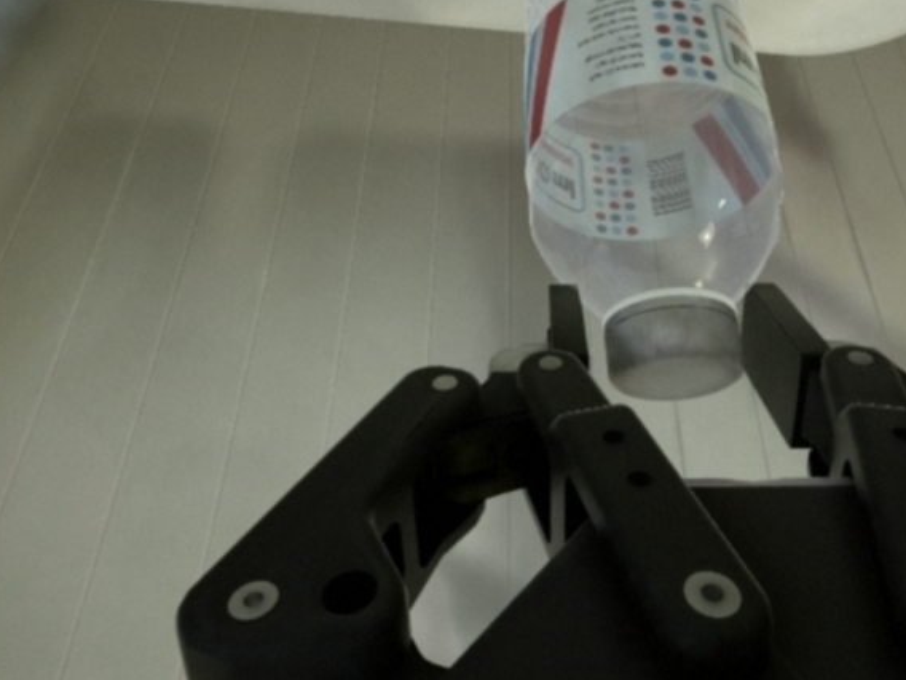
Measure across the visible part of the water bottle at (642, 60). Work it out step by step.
Real size ≈ 5.8 cm
Edges: (524, 76), (752, 46)
Size in the image = √((752 - 524)² + (76 - 46)²) = 230 px
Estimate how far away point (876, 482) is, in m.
0.085
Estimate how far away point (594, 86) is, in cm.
15.6
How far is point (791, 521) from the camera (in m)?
0.087
